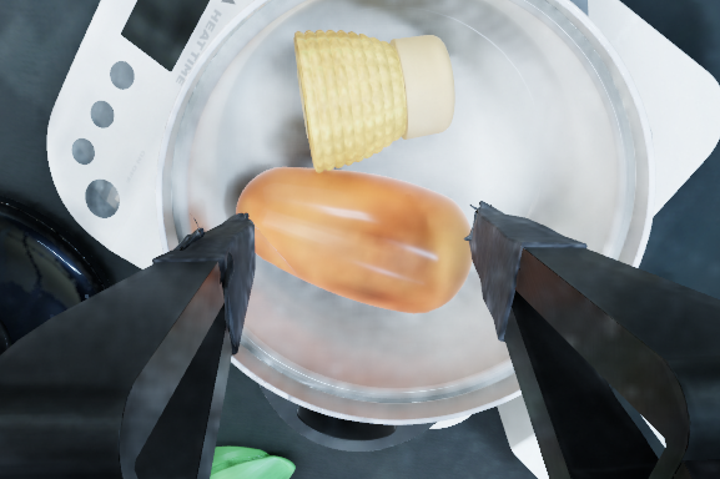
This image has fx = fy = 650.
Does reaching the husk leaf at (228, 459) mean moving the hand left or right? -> left
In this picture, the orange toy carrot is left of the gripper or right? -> right
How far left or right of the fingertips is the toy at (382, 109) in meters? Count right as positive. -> 0.007
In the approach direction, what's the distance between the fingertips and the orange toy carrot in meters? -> 0.014
